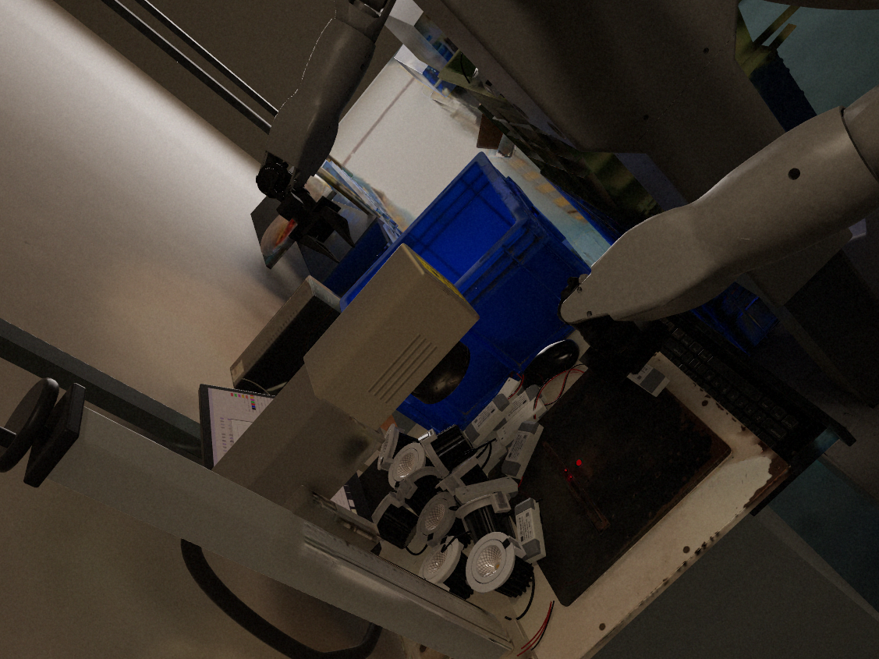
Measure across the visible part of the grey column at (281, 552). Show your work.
Real span ≈ 7.7 cm
Edge pixels: (269, 577), (300, 517)
Span in the image = sqrt((300 - 269)^2 + (577 - 517)^2) = 68 px
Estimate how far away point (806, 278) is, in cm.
121.4
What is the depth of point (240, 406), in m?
1.430
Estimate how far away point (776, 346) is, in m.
1.667
